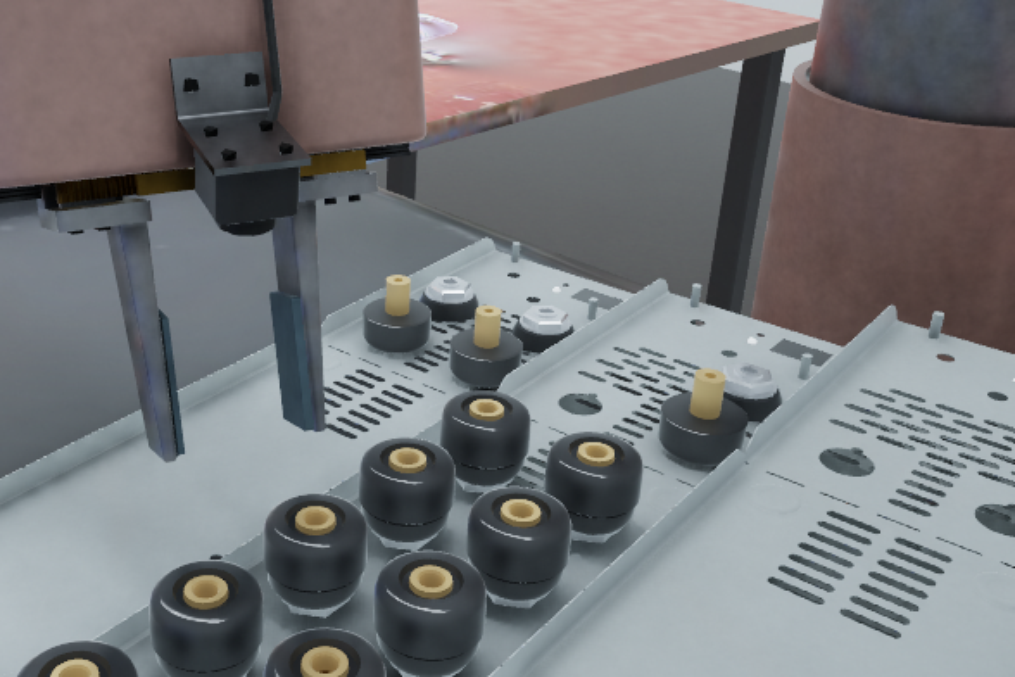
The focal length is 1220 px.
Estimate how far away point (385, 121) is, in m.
0.372
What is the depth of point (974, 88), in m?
0.656
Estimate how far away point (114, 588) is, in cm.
40.8
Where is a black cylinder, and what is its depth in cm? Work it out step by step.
Pixel: (408, 493)
Endpoints: (406, 437), (406, 541)
Span in the image = 541 - 437 = 104 px
Physical span ≈ 3.5 cm
Depth = focal length * physical span / span in the image = 1220 * 3.5 / 104 = 41.1 cm
